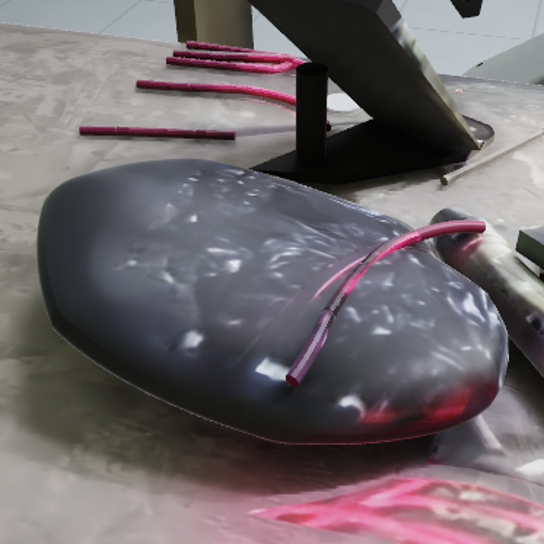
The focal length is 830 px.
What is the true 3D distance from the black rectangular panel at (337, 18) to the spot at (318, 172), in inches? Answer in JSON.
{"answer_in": 3.9}
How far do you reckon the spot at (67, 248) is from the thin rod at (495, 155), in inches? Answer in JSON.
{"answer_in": 10.4}
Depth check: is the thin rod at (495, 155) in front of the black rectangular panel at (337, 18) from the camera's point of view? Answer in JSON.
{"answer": false}
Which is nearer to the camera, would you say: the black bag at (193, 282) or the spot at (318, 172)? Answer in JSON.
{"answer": "black bag at (193, 282)"}
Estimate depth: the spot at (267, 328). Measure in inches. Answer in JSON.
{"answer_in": 12.8}
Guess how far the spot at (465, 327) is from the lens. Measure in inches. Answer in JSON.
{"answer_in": 13.0}
